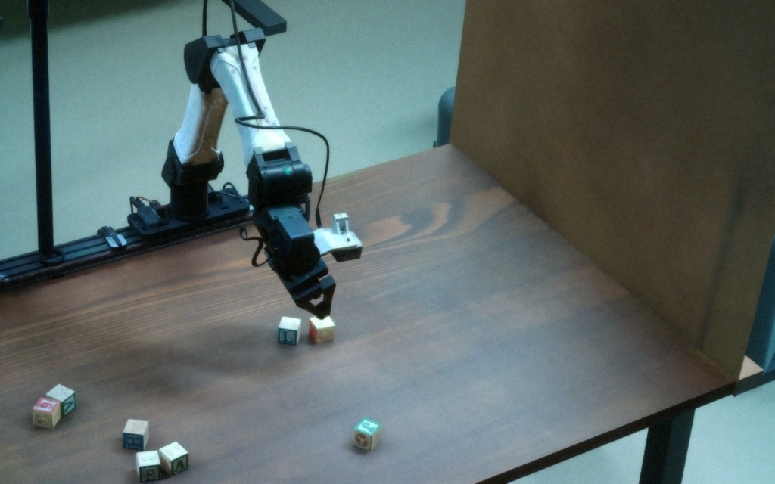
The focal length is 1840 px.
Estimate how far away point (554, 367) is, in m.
2.812
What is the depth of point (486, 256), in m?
3.057
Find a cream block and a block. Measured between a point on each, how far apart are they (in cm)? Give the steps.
Cream block: at (52, 415), depth ≈ 261.0 cm
Block: at (173, 454), depth ≈ 254.5 cm
Gap in the image plane ≈ 18.6 cm
Depth gap = 261.0 − 254.5 = 6.5 cm
Distance = √(gap in the image plane² + depth gap²) = √(18.6² + 6.5²) = 19.7 cm
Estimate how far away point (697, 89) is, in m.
2.738
